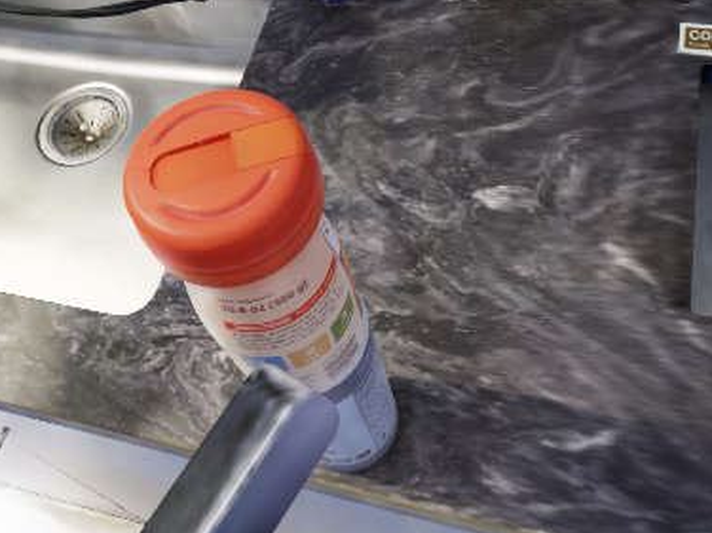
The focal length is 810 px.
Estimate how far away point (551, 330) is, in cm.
60.4
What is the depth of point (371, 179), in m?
0.703
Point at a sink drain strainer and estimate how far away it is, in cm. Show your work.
Pixel: (88, 131)
Edge pixels: (51, 143), (117, 110)
Span in pixels = √((117 - 51)² + (143 - 110)²) = 74 px
Real span ≈ 9.0 cm
Distance from the camera = focal length × real span / span in pixels = 810 × 9.0 / 74 = 98.5 cm
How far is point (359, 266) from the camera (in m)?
0.660
